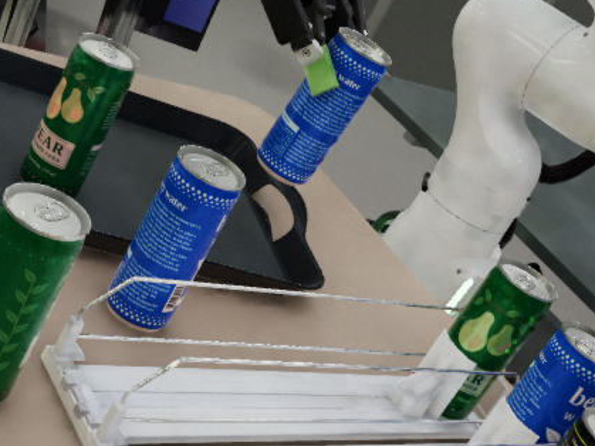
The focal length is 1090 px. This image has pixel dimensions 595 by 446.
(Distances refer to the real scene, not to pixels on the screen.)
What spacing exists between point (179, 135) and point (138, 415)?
47.1 cm

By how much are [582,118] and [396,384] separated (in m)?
0.461

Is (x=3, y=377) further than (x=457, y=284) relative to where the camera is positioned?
No

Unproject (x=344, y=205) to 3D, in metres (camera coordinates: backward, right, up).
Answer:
(-1.181, 0.050, 0.019)

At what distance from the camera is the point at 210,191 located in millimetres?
733

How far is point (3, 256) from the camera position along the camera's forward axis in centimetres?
58.3

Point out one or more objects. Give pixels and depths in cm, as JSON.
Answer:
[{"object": "green soda can", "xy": [34, 247], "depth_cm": 57.8}, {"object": "blue water can", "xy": [300, 142], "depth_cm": 90.7}]

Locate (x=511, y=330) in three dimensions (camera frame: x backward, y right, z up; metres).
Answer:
(-0.833, 0.161, -0.081)

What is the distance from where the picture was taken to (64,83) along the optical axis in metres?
0.831

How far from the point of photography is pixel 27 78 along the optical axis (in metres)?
1.026

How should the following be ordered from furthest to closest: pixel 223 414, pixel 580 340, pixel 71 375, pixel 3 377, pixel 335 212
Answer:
pixel 335 212 → pixel 580 340 → pixel 223 414 → pixel 71 375 → pixel 3 377

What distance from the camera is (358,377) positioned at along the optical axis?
867mm

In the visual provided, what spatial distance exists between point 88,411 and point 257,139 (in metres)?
0.603

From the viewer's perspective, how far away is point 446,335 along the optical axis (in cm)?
86.1

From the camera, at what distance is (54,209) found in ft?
1.979

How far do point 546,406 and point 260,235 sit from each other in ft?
1.074

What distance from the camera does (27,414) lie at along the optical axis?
65.3 cm

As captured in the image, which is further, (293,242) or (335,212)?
(335,212)
